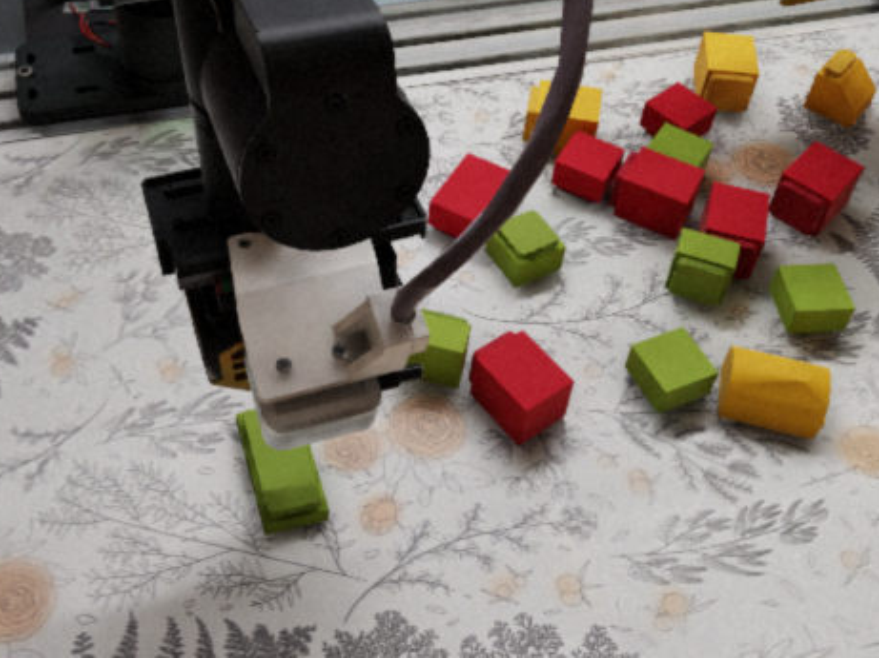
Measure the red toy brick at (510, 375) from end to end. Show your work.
True span: about 5.4 cm
Edges: (482, 345), (554, 423)
Span in the image = sqrt((554 - 482)^2 + (423 - 345)^2) = 106 px
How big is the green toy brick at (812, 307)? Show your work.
True span: about 3.7 cm
Edges: (810, 265), (814, 333)
Span in the image = sqrt((814 - 810)^2 + (333 - 265)^2) = 68 px
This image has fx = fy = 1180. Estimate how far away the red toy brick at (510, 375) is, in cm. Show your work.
Depth = focal length * true span / span in the image = 1180 * 5.4 / 106 = 60.1 cm
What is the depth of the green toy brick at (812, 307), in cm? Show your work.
Depth = focal length * true span / span in the image = 1180 * 3.7 / 68 = 64.2 cm
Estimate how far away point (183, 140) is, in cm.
74.3
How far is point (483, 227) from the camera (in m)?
0.318
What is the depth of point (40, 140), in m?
0.743
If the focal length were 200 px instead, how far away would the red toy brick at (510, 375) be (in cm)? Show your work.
Depth = focal length * true span / span in the image = 200 * 5.4 / 106 = 10.2 cm
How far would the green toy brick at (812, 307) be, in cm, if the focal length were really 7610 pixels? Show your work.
Depth = focal length * true span / span in the image = 7610 * 3.7 / 68 = 414.1 cm
